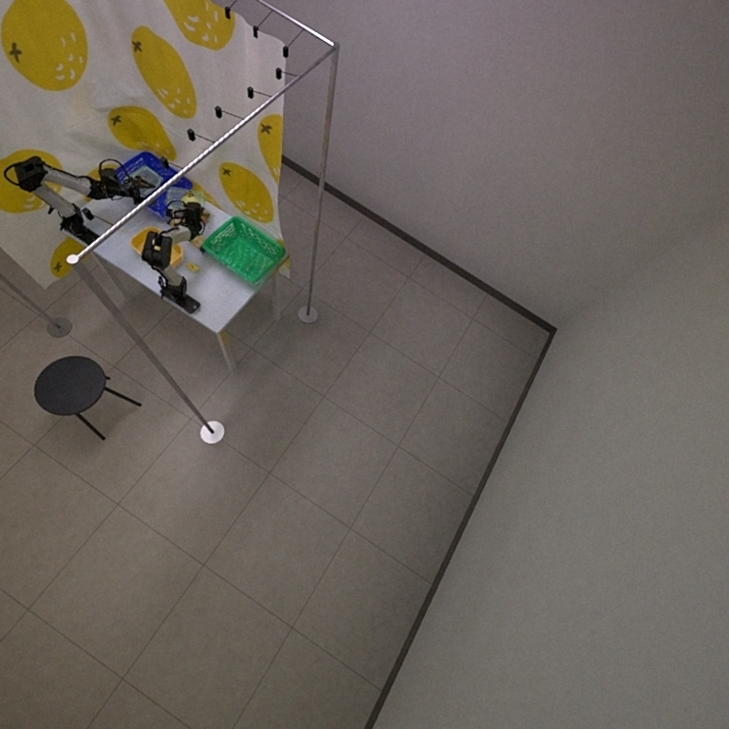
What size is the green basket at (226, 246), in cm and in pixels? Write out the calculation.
Actual size ≈ 35.7 cm
Edge pixels: (216, 228), (271, 268)
Size in pixels = √((271 - 216)² + (268 - 228)²) = 68 px
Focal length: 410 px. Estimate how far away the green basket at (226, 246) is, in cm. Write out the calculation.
Depth = focal length · actual size / size in pixels = 410 · 35.7 / 68 = 215.3 cm
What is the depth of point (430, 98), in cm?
233.6
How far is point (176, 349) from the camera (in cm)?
268.6
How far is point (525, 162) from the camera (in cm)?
233.1
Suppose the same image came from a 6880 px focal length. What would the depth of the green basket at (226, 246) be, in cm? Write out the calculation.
Depth = focal length · actual size / size in pixels = 6880 · 35.7 / 68 = 3612.0 cm
